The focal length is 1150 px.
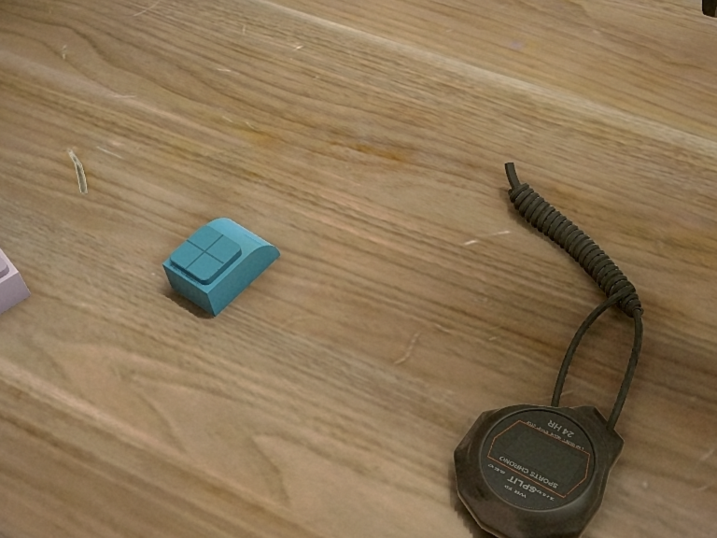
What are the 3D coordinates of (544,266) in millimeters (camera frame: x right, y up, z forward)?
(91, 1, 558)

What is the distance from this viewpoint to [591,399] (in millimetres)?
508

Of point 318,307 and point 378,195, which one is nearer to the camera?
point 318,307

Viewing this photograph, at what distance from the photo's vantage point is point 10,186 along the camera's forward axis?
0.637 metres

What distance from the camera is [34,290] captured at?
58.7 cm

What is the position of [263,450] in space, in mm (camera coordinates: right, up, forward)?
(-42, -81, 512)

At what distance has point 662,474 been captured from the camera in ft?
1.581

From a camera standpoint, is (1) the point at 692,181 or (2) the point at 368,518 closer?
(2) the point at 368,518

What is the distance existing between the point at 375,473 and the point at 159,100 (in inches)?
11.00

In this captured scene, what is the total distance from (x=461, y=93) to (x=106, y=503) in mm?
294

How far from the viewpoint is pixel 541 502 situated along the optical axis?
1.516ft

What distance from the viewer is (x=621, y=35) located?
0.655m

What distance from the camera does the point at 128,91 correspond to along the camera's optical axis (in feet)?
2.215

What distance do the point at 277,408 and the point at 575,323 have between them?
0.144 metres

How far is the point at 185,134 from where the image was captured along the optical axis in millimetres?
646

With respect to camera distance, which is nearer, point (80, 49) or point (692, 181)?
point (692, 181)

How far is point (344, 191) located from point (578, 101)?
13.9cm

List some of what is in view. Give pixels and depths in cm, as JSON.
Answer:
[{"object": "blue toy building block", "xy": [202, 279], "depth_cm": 54.8}]
